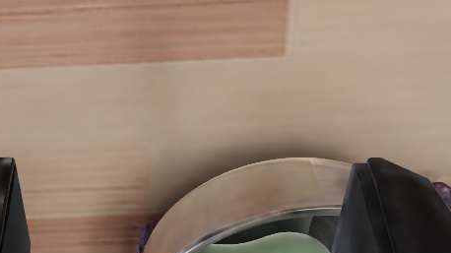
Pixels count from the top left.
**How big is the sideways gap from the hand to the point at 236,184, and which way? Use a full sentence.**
The left/right gap between the gripper fingers and the point at 236,184 measures 1.6 centimetres to the right.

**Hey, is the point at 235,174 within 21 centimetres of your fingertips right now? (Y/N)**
Y

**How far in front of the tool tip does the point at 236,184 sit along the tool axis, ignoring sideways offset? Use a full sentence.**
The forward offset of the point at 236,184 from the gripper's fingertips along the gripper's axis is 6.0 centimetres.

